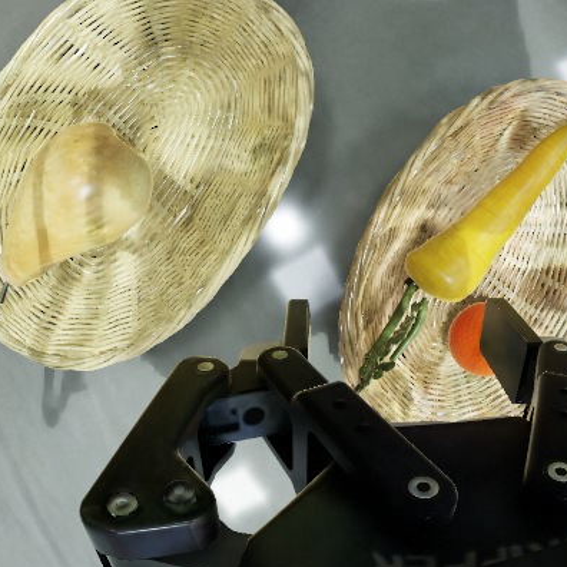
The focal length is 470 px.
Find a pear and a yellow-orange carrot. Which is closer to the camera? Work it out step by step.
Pear: pixel (100, 178), depth: about 20.1 cm
Yellow-orange carrot: pixel (498, 215), depth: about 23.9 cm
Compare the depths: 20.1 < 23.9
Closer: pear
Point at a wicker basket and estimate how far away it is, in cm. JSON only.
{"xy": [262, 176], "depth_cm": 23.1}
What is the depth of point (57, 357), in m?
0.23
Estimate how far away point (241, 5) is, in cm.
21.4
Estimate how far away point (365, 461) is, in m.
0.07
